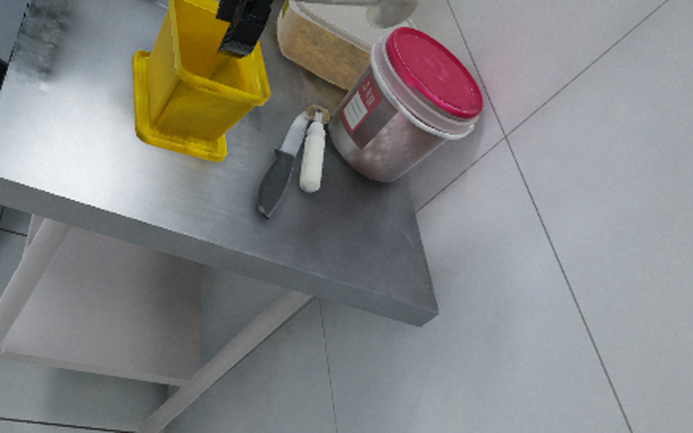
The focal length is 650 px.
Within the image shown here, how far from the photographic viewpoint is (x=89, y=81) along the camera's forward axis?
735 millimetres

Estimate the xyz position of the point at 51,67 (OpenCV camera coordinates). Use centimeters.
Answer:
(-33.3, -16.8, 71.2)

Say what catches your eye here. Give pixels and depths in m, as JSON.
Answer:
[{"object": "white handled pastry wheel", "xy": [310, 157], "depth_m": 0.867}, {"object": "clear bucket", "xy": [389, 110], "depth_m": 0.877}, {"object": "black handled knife", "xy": [273, 186], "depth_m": 0.804}]

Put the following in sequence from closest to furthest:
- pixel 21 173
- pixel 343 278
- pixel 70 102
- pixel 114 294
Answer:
pixel 21 173, pixel 70 102, pixel 343 278, pixel 114 294

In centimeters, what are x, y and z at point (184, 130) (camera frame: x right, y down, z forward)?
(-19.1, -10.1, 75.4)

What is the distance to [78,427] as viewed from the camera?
1.374 metres

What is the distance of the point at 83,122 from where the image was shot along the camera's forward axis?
2.276ft

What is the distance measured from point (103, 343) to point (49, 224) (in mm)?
451

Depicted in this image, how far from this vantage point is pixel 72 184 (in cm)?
63.9

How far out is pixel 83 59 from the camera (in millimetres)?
749

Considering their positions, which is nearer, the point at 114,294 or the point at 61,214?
the point at 61,214

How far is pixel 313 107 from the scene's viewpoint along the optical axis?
0.966m

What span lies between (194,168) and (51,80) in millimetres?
184

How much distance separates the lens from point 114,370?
48.09 inches

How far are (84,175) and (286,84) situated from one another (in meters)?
0.403

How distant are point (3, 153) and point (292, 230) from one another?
332 mm

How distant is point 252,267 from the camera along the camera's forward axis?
75.2 centimetres

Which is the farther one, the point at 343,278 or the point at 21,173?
the point at 343,278
